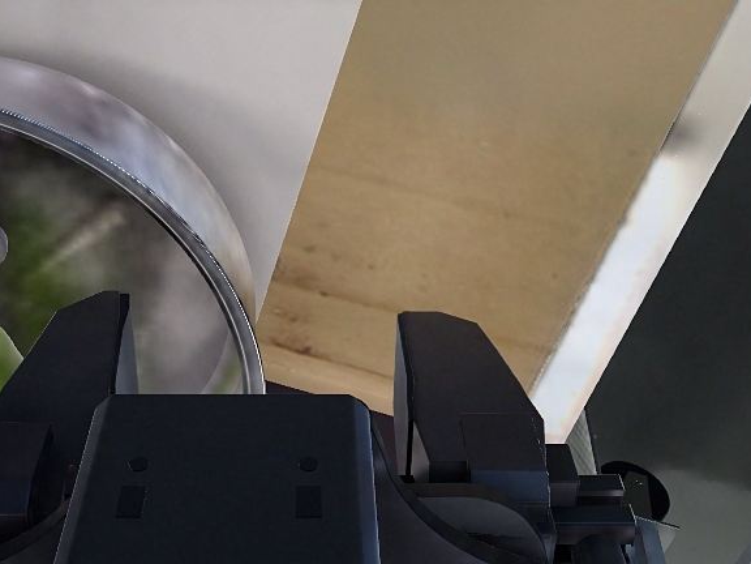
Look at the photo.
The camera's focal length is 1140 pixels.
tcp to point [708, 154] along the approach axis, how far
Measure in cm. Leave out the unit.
10.3
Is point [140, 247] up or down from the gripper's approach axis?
up
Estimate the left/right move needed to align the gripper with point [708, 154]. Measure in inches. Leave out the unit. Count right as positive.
4.2
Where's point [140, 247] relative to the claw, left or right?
left
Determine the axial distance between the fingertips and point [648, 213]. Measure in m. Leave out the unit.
0.104
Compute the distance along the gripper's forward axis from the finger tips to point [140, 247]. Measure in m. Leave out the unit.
0.012
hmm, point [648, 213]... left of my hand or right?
right
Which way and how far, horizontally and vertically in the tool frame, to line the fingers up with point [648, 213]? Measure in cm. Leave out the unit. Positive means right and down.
[9.5, 2.7]
